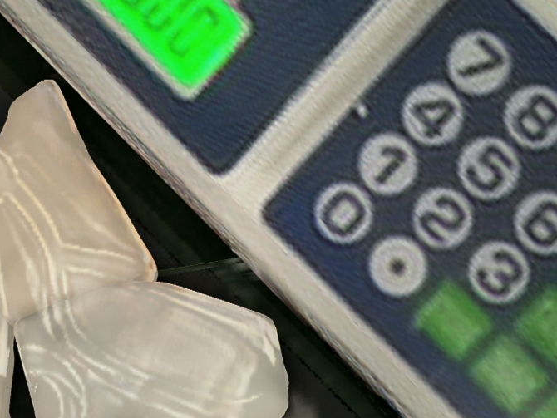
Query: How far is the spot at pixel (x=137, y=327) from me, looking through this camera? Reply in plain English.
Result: It's roughly 39.5 cm from the lens.
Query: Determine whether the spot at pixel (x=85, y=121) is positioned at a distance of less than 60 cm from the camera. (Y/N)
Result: Y
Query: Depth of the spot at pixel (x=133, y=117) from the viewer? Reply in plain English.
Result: The depth is 40.6 cm.
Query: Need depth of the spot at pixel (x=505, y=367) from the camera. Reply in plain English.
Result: The camera is 38.5 cm from the spot at pixel (x=505, y=367).
